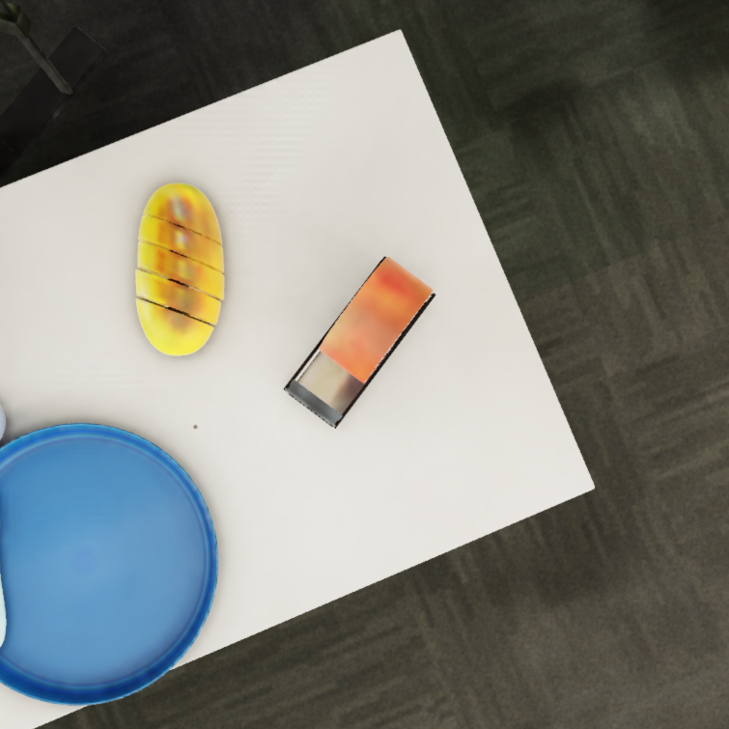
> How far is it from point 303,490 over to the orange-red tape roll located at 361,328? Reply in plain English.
Point 303,490 and the orange-red tape roll located at 361,328 are 18cm apart.
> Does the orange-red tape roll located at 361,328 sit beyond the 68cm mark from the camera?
Yes.
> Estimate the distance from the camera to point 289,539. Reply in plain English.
The distance from the camera to point 289,539 comes out to 105cm.
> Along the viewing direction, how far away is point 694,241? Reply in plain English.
The estimated depth of point 694,241 from the camera is 215cm.
